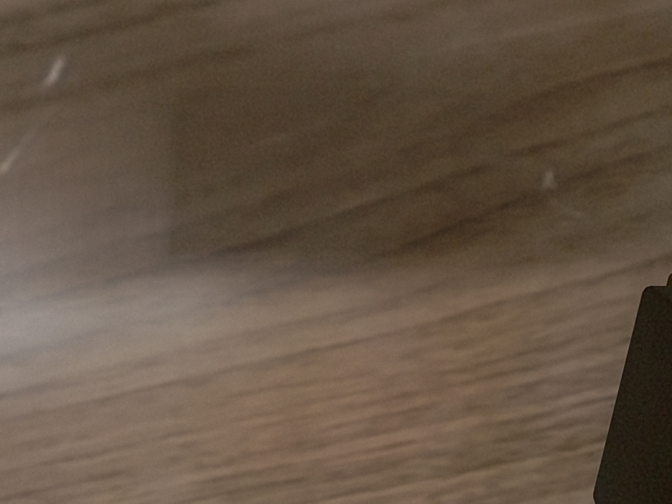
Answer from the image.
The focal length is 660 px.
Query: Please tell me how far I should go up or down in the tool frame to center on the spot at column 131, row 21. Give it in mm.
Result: Up by 35 mm
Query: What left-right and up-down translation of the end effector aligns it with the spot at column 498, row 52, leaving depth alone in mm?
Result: Right by 45 mm, up by 29 mm
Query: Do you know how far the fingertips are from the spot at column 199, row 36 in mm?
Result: 76 mm
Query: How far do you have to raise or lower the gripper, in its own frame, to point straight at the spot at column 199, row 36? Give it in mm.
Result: Up by 32 mm
